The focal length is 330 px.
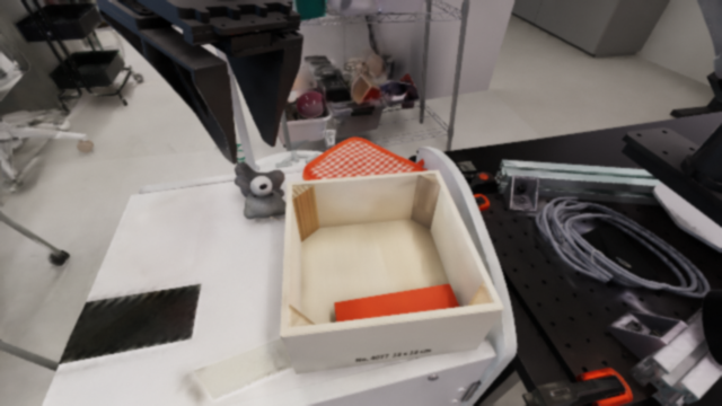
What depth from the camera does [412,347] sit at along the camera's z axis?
217mm

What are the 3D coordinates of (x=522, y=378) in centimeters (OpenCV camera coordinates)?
(17.6, 19.1, 35.5)

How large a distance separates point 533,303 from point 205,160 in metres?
1.749

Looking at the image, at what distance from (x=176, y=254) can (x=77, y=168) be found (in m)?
1.914

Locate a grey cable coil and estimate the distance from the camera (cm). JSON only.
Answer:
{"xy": [607, 255], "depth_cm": 41.7}

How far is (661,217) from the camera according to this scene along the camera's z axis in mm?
494

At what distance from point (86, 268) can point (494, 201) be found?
1.484 meters

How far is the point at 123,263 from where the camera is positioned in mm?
287

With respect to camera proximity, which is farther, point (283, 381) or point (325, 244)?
point (325, 244)

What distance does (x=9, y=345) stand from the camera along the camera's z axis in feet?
2.626

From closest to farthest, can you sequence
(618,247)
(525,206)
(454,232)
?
(454,232), (618,247), (525,206)

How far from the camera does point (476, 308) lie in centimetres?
19.3

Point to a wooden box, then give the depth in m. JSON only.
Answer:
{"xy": [377, 232], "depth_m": 0.309}

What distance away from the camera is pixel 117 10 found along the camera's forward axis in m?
0.192

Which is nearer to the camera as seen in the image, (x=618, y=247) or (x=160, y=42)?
(x=160, y=42)

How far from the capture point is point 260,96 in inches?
9.77

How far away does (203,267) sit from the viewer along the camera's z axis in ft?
0.935

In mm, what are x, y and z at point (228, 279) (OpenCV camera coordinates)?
(-113, 65, 277)

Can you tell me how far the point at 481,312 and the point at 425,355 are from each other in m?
0.063

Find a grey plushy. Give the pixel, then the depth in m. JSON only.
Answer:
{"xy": [260, 199], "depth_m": 0.310}
